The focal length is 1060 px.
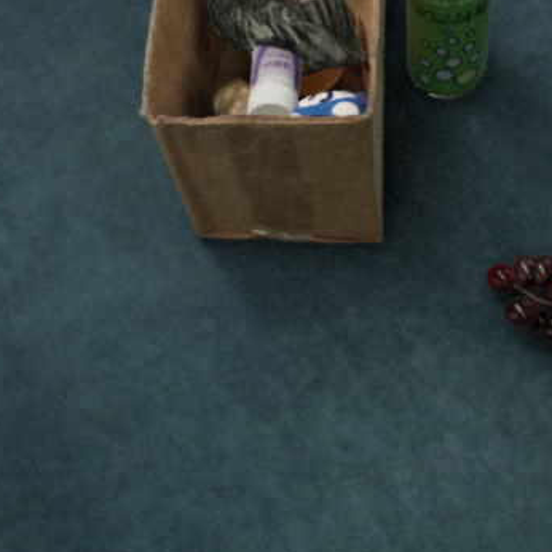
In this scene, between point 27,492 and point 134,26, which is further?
point 134,26

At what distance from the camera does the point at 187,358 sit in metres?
0.709

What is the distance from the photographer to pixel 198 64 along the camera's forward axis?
73.3 cm

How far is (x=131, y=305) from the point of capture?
731 mm

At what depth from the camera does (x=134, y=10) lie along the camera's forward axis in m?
0.842

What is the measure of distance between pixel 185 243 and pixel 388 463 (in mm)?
208

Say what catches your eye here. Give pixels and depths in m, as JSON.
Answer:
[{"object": "green can", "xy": [449, 19], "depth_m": 0.685}, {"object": "white capped tube", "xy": [265, 66], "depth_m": 0.691}]

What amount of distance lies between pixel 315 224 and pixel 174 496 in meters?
0.199

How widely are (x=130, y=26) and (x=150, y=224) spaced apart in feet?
0.597

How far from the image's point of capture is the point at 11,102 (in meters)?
0.817

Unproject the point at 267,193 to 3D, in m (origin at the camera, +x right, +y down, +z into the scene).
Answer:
(-0.006, -0.052, 0.677)

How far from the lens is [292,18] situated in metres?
0.702

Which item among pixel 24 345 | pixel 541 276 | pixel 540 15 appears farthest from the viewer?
pixel 540 15

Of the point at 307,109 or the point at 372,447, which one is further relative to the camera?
the point at 372,447

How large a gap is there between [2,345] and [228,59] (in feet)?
0.889

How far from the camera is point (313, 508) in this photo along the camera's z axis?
65.8cm

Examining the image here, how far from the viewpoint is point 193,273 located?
0.736m

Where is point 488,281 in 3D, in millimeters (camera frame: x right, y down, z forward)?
(137, 3, 689)
